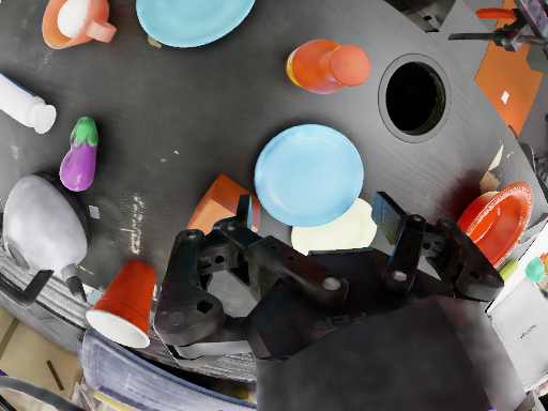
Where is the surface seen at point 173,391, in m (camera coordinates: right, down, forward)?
(-0.169, 0.313, 0.289)

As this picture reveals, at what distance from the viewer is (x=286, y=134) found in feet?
0.623

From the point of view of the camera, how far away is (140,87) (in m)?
0.167

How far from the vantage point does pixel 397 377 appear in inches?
1.15

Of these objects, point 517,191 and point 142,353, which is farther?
point 142,353

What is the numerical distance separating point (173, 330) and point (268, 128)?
6.73 inches

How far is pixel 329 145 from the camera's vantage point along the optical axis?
0.198 m

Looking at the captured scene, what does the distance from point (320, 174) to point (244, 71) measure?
11.2 cm

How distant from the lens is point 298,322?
66mm

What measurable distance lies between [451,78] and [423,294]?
0.717 ft

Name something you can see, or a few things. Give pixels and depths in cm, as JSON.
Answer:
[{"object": "purple eggplant", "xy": [80, 152], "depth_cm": 16.4}, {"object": "blue plate", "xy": [328, 166], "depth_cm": 20.8}, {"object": "orange bottle", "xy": [301, 58], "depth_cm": 10.5}, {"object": "silver kettle", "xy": [39, 218], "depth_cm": 16.5}, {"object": "red cup", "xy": [134, 294], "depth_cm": 22.5}]

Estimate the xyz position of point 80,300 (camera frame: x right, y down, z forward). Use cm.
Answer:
(-34.8, 17.1, 30.5)

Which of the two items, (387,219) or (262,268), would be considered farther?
(387,219)

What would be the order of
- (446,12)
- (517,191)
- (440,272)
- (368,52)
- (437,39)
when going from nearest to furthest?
1. (440,272)
2. (368,52)
3. (517,191)
4. (446,12)
5. (437,39)

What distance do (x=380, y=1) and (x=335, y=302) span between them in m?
0.222

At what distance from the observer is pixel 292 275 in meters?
0.077

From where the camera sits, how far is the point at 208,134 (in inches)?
7.67

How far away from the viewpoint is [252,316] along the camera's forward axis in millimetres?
70
